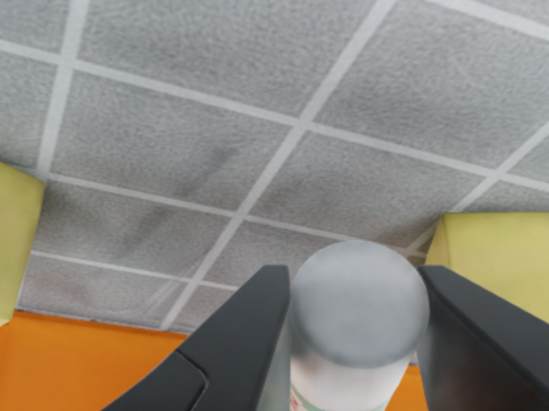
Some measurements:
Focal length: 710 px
How much distance separates the camera from the spot at <245, 48>? Tell me briefly. The spot at <245, 48> lies at roughly 12.7cm from the camera.
Which sits further from the lens, the spot at <42, 323> or the spot at <241, 293>? Answer in a sentence. Measured from the camera, the farther of the spot at <241, 293> and the spot at <42, 323> is the spot at <42, 323>.
Estimate the camera's range to the spot at <525, 70>. Tell me briefly. Measured from the camera, the spot at <525, 70> is 13.2cm away.
Depth comparison between the spot at <277, 50> and the spot at <538, 404>: which is farther? Answer in a sentence. Ranking the spot at <277, 50> and the spot at <538, 404> by depth, the farther comes out as the spot at <277, 50>.
